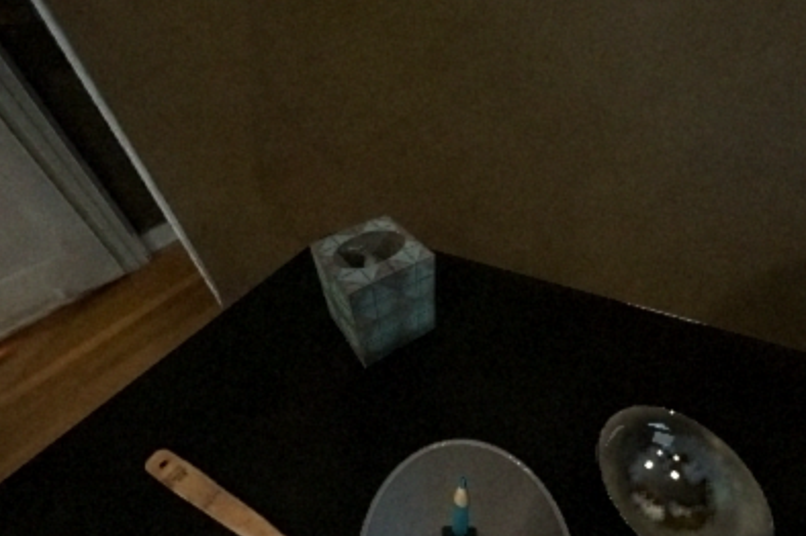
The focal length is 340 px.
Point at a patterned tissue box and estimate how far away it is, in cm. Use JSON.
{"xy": [354, 293], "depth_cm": 34.6}
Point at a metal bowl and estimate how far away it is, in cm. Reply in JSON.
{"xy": [708, 532], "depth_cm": 28.0}
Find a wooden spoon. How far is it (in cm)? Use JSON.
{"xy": [238, 516], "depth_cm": 30.0}
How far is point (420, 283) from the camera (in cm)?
40.0
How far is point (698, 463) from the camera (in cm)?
30.9
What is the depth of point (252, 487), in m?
0.323
